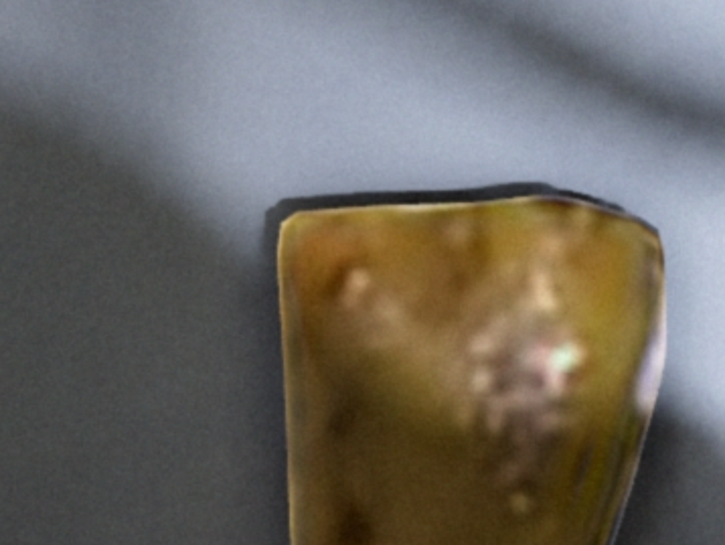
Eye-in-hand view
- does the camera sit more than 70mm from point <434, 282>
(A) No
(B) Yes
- (B) Yes
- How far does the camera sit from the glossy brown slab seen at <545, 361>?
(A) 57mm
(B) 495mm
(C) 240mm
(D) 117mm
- (D) 117mm
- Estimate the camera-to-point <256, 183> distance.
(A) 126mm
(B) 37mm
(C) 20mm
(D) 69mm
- (A) 126mm
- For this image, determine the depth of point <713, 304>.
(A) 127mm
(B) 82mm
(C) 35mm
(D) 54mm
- (A) 127mm
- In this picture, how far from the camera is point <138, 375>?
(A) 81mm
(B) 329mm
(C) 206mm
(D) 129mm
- (D) 129mm
